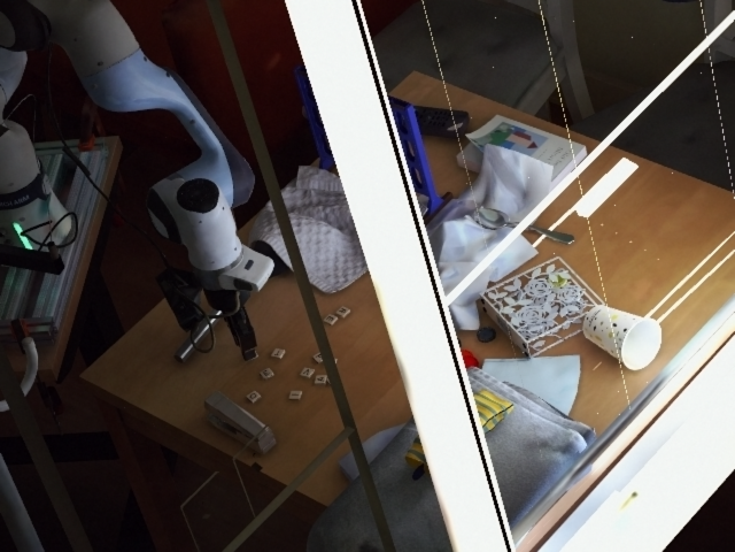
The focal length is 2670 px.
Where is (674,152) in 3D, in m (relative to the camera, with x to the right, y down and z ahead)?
(0.577, -0.232, 5.010)

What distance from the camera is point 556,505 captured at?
13.442 ft

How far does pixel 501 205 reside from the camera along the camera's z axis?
181.09 inches

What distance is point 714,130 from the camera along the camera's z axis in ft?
16.51

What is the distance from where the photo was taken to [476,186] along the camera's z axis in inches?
182.77

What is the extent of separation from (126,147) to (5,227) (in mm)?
1488

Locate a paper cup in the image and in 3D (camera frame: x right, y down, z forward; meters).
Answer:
[598,329], at (0.371, 0.086, 4.267)

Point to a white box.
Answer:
[540,283]

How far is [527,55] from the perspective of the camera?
17.437 feet

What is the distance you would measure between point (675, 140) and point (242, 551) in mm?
1151

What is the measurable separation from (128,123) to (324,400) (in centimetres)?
155.4

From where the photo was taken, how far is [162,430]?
174.96 inches

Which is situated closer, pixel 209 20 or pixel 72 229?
pixel 72 229

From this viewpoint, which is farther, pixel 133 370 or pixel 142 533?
pixel 142 533

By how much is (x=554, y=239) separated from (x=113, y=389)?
0.79m

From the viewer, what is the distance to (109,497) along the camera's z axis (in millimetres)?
5366

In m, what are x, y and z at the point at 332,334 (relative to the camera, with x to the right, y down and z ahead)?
(-0.059, 0.097, 4.478)

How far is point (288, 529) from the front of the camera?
5.20 m

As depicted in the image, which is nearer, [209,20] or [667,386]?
[667,386]
